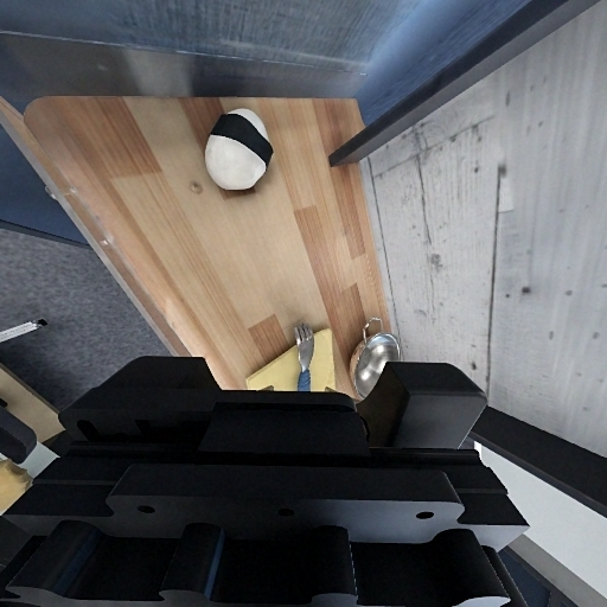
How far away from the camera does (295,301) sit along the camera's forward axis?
0.638 feet

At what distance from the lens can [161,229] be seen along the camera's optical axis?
12.8 centimetres

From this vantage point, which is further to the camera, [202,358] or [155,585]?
[202,358]

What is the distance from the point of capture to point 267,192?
6.42 inches

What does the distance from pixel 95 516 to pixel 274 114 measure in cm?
23.7

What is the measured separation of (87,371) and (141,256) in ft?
2.37

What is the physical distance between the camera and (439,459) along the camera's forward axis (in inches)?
1.36

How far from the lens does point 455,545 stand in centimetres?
2.6

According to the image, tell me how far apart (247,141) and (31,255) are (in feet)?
2.44

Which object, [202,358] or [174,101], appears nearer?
[202,358]

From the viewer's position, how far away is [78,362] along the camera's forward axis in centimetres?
52.8

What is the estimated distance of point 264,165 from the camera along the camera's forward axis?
0.14 meters

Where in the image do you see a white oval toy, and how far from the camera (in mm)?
(240, 167), 125 mm

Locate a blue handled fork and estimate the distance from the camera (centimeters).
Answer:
(305, 378), 19.2 centimeters

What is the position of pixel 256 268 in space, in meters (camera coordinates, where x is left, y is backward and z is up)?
(0.044, -0.167, 0.033)

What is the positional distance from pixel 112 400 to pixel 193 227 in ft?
0.45

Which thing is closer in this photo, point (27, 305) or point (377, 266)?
point (377, 266)

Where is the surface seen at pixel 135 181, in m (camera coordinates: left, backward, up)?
(0.111, -0.118, 0.080)

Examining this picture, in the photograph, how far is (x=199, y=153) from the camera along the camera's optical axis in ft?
0.44
